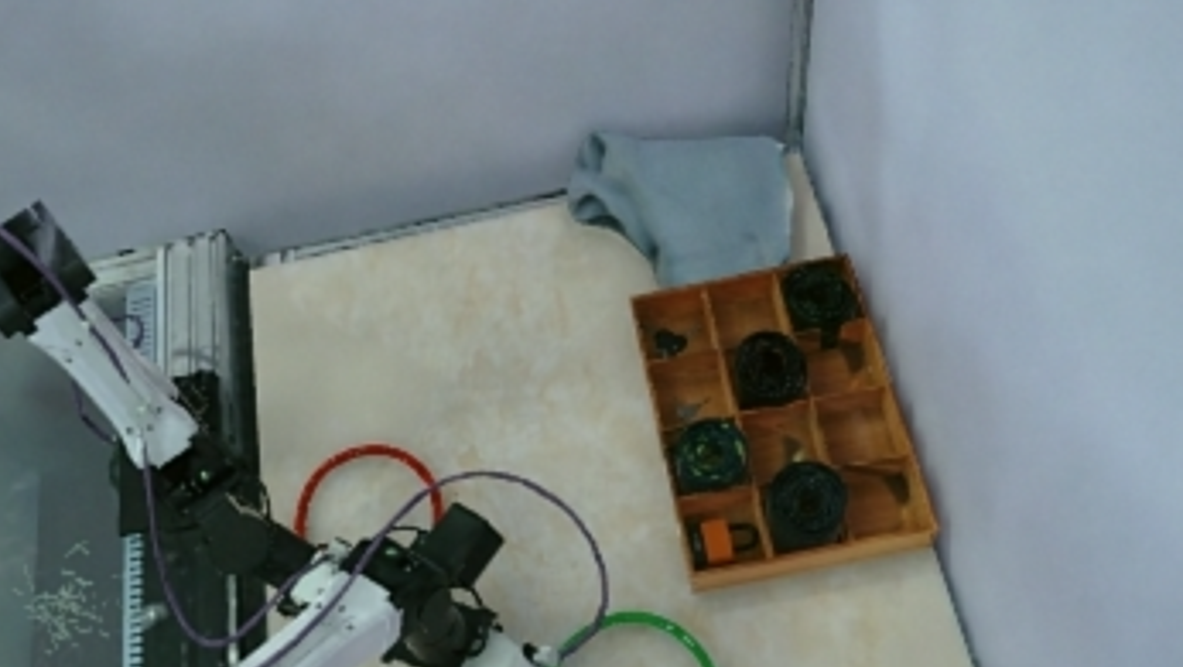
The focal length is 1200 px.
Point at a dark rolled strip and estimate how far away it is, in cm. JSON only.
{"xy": [808, 285], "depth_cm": 136.2}
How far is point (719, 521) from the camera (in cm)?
127.4
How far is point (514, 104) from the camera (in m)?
1.451
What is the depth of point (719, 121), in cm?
154.8
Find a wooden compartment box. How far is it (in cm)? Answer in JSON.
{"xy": [894, 494], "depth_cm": 129.0}
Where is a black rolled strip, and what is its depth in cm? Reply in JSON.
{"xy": [812, 487], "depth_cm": 122.9}
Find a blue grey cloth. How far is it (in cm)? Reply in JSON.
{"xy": [678, 189], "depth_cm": 146.7}
